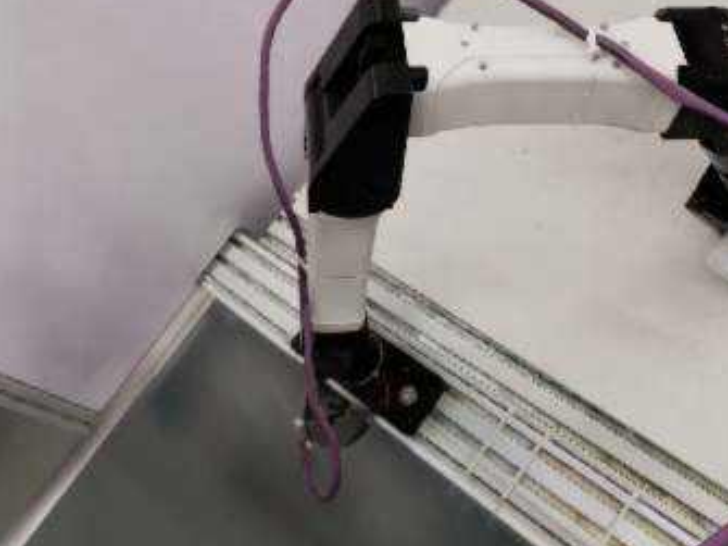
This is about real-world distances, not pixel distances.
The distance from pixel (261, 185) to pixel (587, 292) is 49.8 cm.
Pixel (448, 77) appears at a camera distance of 48.0 cm.
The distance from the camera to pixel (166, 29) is 91.9 cm.
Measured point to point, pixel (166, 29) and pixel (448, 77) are 54.2 cm apart.
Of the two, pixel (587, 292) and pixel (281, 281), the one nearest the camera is pixel (587, 292).
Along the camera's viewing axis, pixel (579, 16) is 97.5 cm out.
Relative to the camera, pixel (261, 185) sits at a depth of 110.8 cm.
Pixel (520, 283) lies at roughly 84.9 cm from the camera.
